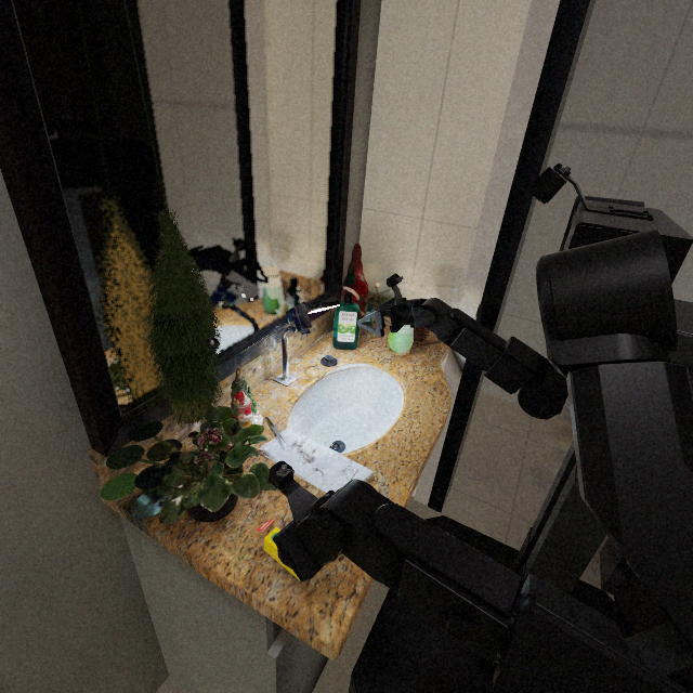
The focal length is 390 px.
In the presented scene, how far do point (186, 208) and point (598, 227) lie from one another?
613mm

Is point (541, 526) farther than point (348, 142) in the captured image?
No

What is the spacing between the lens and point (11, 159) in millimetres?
435

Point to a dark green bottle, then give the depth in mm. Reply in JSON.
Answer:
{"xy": [345, 318], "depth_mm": 1160}

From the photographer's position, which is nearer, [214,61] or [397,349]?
[214,61]

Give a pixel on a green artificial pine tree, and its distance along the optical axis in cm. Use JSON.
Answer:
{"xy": [193, 338], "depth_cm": 64.1}

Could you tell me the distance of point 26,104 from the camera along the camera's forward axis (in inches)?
16.90

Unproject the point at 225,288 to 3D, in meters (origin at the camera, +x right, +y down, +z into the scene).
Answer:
(-0.250, -0.120, 0.817)

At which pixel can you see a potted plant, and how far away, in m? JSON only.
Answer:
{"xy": [205, 485], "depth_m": 0.609}

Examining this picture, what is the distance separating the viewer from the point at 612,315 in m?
0.360

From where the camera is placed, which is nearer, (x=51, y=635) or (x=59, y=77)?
(x=59, y=77)

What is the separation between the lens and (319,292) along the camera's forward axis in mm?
1181

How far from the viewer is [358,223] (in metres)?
1.294

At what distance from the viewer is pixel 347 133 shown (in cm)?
102.4

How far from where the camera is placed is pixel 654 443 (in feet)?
1.078

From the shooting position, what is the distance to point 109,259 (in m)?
0.582

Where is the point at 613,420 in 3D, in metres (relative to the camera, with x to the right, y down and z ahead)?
(0.233, 0.065, 0.345)

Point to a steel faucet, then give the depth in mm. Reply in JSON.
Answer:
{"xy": [282, 380], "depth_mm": 1041}

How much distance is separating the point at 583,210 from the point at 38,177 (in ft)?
2.247

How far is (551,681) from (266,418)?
0.700 m

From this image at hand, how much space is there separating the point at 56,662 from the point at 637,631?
146.2cm
